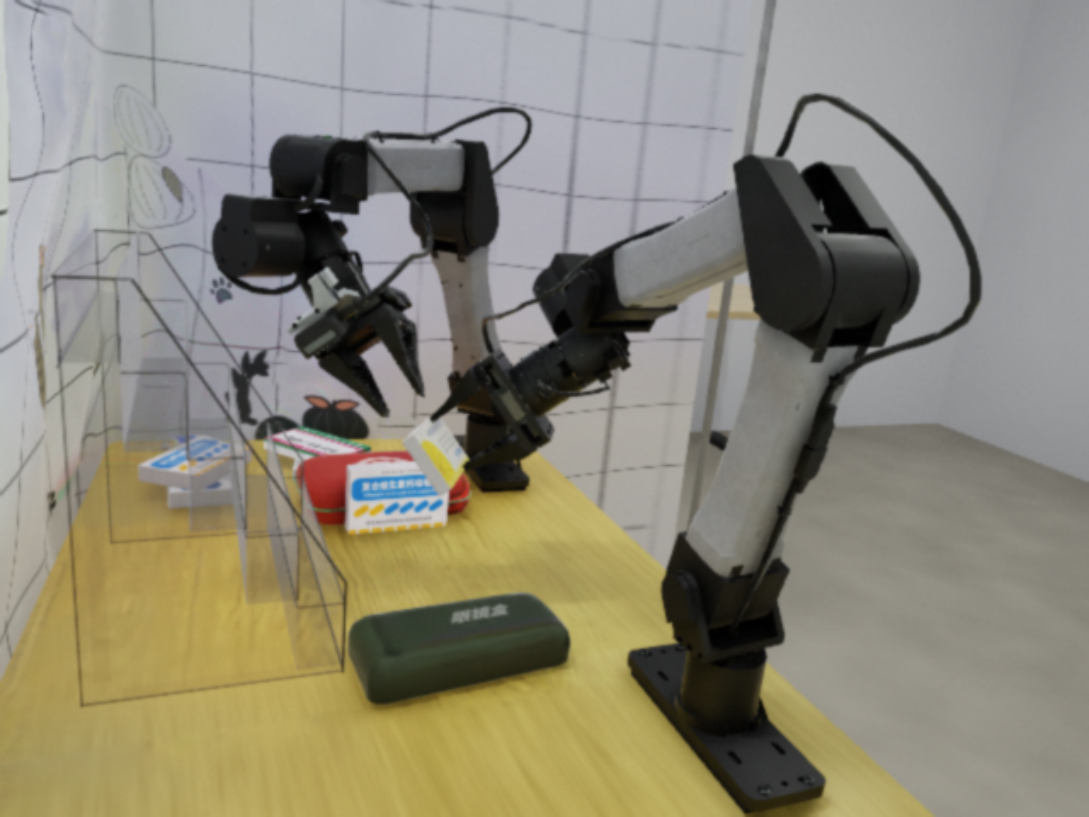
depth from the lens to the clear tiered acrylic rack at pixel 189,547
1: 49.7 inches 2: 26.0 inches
2
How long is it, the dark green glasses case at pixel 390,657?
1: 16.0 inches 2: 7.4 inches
2
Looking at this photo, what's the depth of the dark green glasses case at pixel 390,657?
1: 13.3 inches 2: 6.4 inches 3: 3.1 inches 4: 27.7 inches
4
